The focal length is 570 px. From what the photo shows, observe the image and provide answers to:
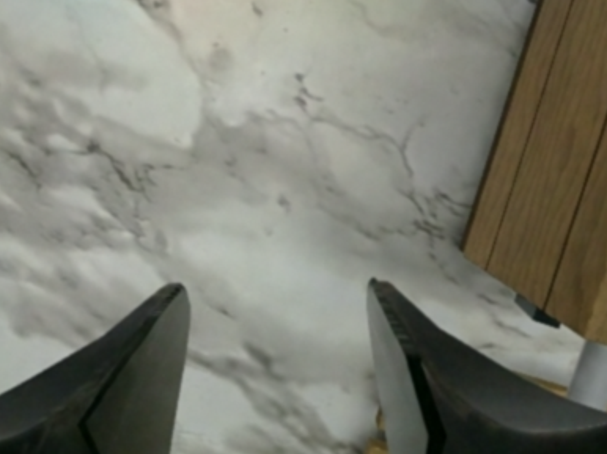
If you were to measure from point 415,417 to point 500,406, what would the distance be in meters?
0.021

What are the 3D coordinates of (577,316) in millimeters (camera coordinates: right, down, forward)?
(65, 21, 136)

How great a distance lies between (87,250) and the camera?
0.807ft

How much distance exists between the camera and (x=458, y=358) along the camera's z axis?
0.095 meters

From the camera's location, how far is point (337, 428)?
10.19 inches

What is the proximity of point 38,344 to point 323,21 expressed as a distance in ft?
0.608

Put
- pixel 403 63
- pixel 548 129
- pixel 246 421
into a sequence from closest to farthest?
pixel 548 129 → pixel 403 63 → pixel 246 421

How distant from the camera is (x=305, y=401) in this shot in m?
0.257

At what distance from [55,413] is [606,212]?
0.404ft

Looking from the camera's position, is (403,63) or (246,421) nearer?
(403,63)

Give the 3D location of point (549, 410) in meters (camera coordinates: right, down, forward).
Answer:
(0.030, 0.022, 0.071)

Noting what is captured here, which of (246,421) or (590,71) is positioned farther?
(246,421)

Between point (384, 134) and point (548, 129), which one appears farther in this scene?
point (384, 134)

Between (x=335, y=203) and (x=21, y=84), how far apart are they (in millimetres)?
142

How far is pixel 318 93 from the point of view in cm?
23.7

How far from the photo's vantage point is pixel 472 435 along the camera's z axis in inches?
2.80

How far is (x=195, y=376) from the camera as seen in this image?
10.03 inches

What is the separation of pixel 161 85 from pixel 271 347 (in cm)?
12.3

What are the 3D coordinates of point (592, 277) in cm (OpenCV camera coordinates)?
(6.8, 1.2, 13.4)

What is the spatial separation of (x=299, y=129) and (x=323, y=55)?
0.033m

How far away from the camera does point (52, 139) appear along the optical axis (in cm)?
23.9

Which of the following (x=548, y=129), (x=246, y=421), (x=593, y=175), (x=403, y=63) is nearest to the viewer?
(x=593, y=175)

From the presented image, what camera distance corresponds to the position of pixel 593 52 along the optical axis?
6.36 inches
